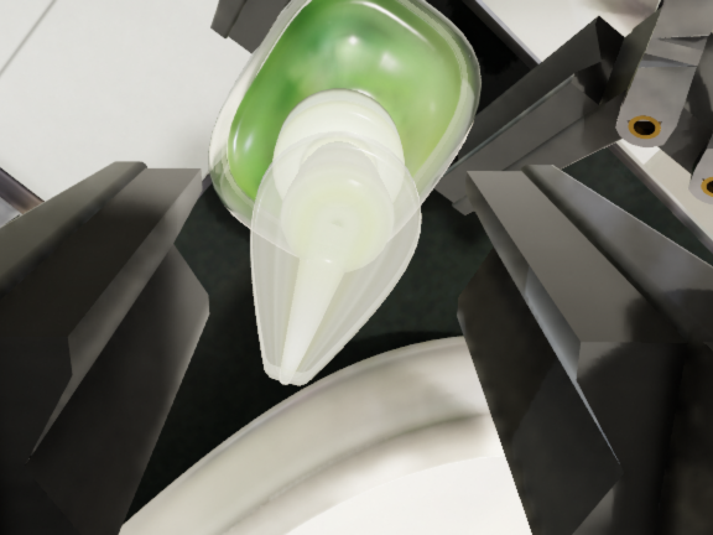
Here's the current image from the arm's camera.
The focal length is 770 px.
How far is the surface at 124,9 to the surface at 50,176?
24.3 cm
Which is more close to camera, the surface at 688,63 or the surface at 124,9?
the surface at 688,63
Depth estimate for the surface at 119,358, please.
7.8 cm
